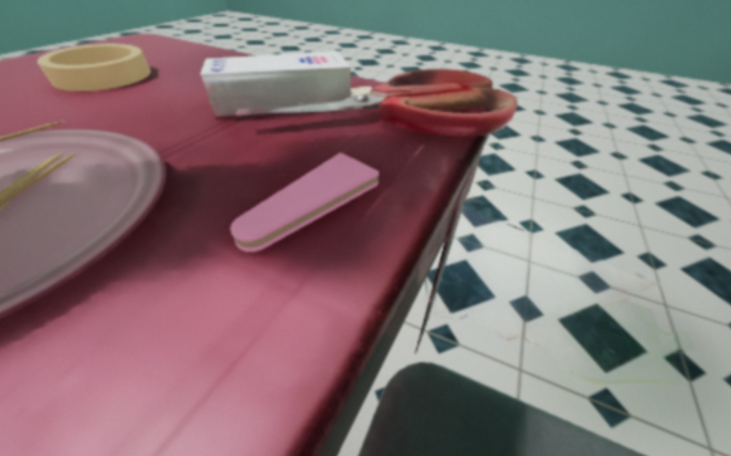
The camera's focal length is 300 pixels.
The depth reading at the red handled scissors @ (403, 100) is 224 mm.
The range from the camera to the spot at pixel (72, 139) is 188 mm.
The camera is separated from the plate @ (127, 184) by 164 mm.
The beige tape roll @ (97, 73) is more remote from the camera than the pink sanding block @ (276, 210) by 116 mm.
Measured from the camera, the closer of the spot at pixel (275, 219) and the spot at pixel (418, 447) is the spot at pixel (275, 219).
